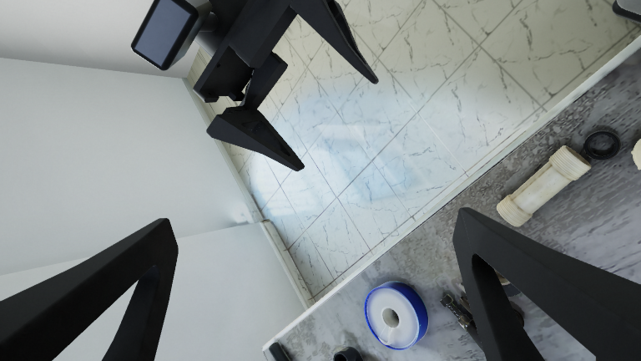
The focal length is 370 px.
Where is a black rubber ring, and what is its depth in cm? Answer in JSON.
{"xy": [585, 144], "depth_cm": 34.5}
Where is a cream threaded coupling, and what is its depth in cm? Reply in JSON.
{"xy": [537, 191], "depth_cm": 36.2}
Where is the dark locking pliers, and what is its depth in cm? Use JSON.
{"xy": [464, 321], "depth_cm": 43.9}
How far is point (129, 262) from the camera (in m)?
0.091
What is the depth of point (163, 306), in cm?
10.9
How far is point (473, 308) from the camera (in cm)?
10.8
